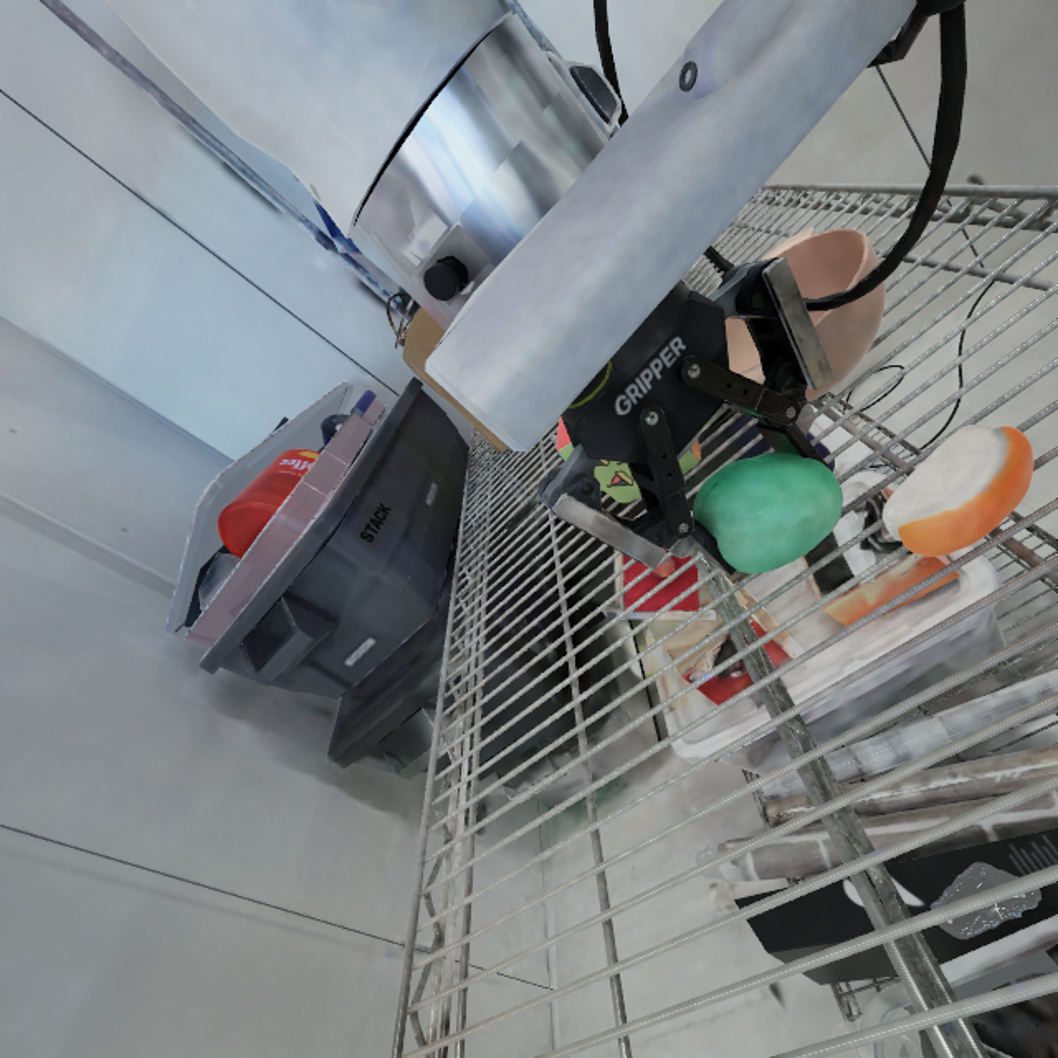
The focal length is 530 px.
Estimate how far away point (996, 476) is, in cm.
20.1
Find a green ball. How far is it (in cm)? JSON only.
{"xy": [772, 491], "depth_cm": 24.6}
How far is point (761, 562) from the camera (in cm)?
25.6
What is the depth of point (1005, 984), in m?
0.452
